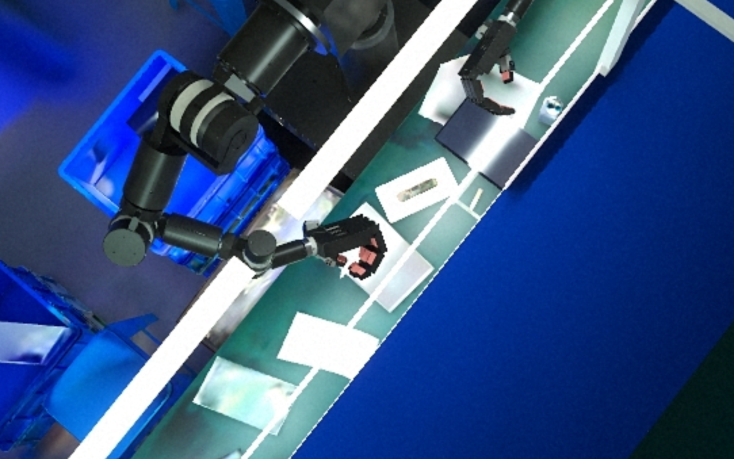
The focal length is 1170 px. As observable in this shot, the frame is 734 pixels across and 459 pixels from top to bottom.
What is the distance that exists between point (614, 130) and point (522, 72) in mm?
493

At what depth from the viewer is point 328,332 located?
3036 millimetres

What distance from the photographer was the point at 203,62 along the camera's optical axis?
3.942 metres

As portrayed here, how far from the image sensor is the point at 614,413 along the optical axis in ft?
8.458

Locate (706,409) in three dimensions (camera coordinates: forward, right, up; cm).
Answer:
(293.6, 84.3, -44.7)

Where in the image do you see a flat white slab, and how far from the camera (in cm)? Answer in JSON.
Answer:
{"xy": [427, 180], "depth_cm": 306.6}

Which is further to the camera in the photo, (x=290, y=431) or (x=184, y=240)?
(x=290, y=431)

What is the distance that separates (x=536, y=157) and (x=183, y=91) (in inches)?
32.10

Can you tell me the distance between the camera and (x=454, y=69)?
310.7cm

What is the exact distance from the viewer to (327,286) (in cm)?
305.5

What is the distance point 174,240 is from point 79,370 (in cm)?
79.3

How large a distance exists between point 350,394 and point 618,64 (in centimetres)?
96.9

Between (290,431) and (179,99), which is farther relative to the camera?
(290,431)

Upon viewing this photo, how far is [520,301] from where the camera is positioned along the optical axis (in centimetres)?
262.8

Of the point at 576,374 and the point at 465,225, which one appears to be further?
the point at 465,225

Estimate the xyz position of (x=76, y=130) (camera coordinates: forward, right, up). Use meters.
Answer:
(3.945, -0.979, 0.333)

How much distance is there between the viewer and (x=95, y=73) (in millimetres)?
3968

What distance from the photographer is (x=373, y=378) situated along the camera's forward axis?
2.631 meters
